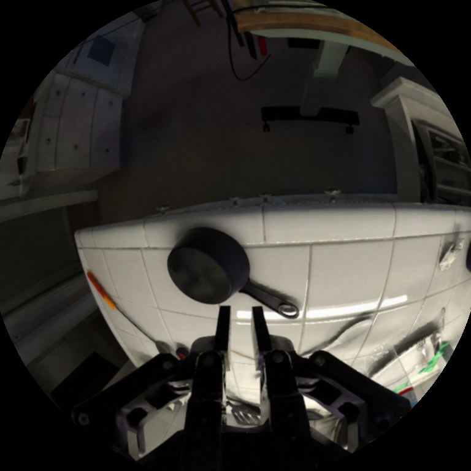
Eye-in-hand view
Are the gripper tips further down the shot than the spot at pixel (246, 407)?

No.

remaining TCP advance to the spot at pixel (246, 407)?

About 68 mm, forward only.

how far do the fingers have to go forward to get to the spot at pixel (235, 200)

About 345 mm, forward only.

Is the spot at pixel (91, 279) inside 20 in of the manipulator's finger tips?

Yes.

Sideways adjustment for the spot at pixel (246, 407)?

Roughly 25 mm to the right.

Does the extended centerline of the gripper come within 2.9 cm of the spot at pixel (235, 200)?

No.

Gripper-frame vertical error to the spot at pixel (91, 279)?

It's 83 mm down.

